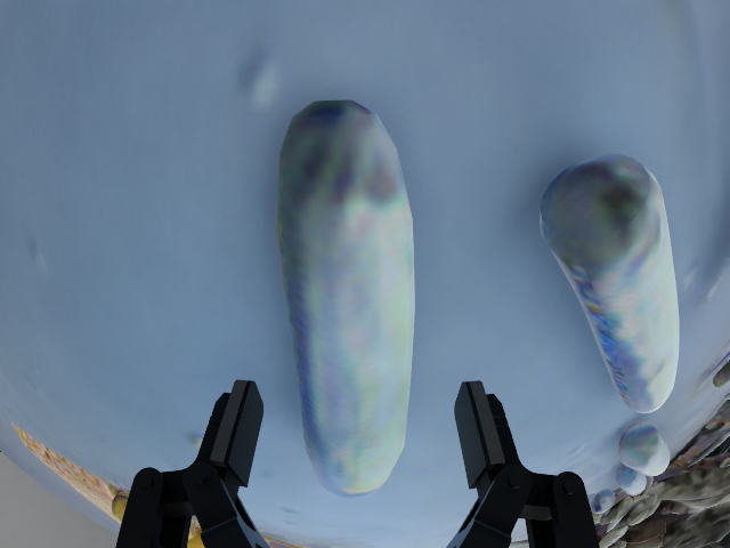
estimated 3D distance, the loose white cob at (x=346, y=270) to the spot at (x=226, y=525)	0.077 metres.
the loose white cob at (x=346, y=270) z distance from camera	0.081 metres.
the spot at (x=365, y=164) depth	0.073 metres.
the spot at (x=503, y=531) camera distance	0.064 metres.
